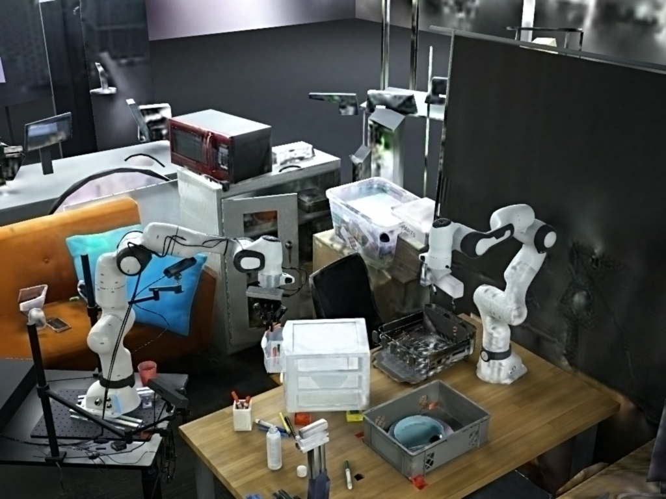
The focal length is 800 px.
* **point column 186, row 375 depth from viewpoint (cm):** 338
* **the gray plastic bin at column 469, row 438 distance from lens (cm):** 300
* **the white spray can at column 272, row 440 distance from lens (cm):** 279
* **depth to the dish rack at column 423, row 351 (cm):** 352
